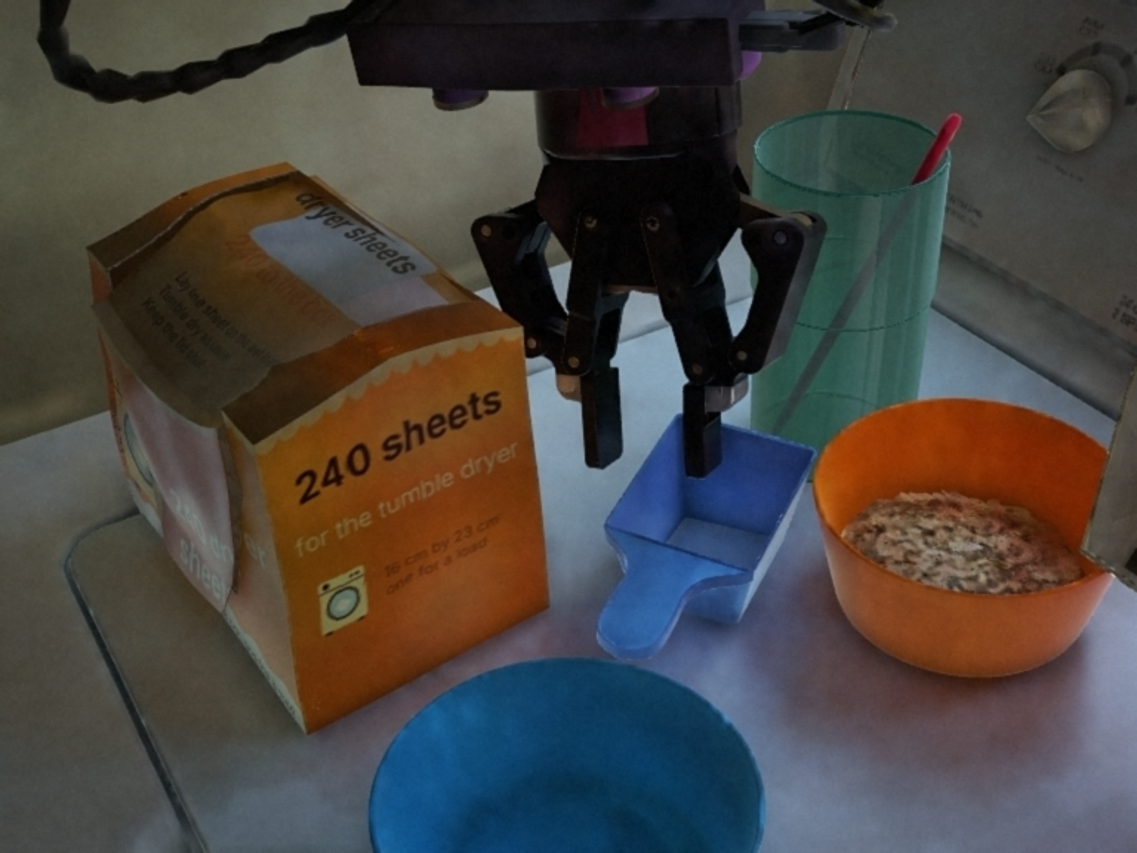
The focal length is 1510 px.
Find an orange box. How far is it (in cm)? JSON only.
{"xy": [287, 356], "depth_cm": 51.9}
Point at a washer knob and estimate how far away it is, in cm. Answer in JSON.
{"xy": [1065, 128], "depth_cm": 72.3}
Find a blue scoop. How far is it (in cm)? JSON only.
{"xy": [637, 616], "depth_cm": 53.2}
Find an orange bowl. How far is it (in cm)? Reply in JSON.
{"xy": [853, 476], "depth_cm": 60.4}
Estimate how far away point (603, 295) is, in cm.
57.8
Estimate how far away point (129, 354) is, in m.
0.566
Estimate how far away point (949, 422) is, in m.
0.611
